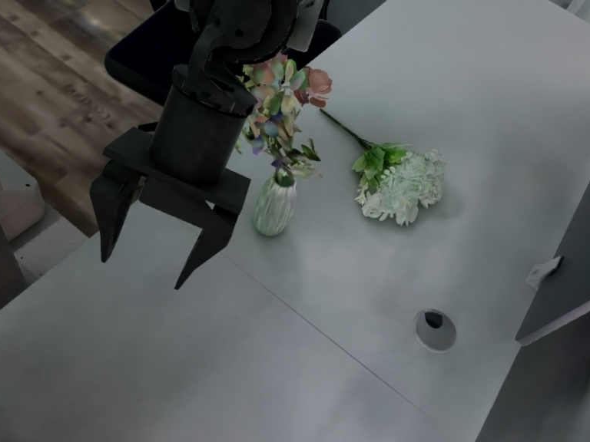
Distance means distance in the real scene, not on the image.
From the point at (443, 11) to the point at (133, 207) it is 0.92 m.
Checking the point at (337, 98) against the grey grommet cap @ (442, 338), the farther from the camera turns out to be the point at (337, 98).
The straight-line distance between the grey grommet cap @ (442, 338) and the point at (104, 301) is 0.50 m.
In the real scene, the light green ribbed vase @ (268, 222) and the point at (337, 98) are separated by 0.37 m, point to point.
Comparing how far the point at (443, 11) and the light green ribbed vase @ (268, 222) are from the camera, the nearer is the light green ribbed vase @ (268, 222).
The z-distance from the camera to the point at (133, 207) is 0.81 m.
